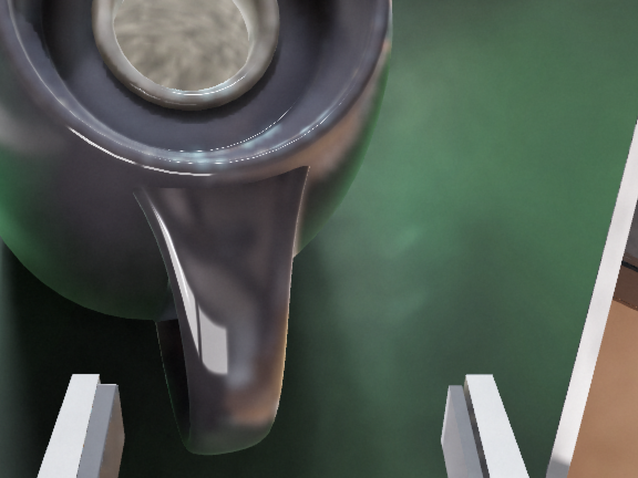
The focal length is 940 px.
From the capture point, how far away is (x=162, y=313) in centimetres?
27.0

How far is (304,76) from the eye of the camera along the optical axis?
20.9 centimetres

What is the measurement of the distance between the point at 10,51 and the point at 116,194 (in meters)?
0.034

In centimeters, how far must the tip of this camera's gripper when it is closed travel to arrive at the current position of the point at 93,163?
6.5

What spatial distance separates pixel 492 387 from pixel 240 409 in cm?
8.2

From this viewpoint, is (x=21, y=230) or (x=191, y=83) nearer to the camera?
(x=21, y=230)

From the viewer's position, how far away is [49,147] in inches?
7.21

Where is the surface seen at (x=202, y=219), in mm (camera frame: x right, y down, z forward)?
(-23, -4, 185)

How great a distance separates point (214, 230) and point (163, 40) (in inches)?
6.56

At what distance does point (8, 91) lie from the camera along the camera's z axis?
18.1 cm

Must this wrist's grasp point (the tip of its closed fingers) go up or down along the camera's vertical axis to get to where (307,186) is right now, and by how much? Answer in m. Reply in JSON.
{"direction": "up", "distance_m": 0.038}

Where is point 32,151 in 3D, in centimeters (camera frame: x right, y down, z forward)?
(-5.8, -1.8, 18.8)

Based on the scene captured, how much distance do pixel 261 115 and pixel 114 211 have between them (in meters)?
0.039

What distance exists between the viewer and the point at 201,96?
0.201 metres

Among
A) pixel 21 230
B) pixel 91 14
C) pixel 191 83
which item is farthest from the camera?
pixel 191 83

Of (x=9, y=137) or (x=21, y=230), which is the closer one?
(x=9, y=137)

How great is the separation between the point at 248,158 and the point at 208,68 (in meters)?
0.171

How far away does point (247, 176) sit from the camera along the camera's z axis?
18.4 centimetres

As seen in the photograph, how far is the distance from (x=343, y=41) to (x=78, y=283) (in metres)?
0.103

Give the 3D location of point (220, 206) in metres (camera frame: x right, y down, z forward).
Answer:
(-0.019, -0.006, 0.185)

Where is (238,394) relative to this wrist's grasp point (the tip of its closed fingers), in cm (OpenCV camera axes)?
(-1.2, 0.7, 5.9)

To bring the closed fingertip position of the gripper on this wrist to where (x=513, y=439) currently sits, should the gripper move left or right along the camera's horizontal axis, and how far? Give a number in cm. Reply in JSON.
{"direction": "right", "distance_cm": 3.3}

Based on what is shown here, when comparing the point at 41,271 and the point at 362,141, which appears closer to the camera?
the point at 362,141

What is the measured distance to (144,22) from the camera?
31.6 centimetres

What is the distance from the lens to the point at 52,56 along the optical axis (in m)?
0.196

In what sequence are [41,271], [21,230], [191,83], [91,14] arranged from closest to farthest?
[91,14], [21,230], [41,271], [191,83]

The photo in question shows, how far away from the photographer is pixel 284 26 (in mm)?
211
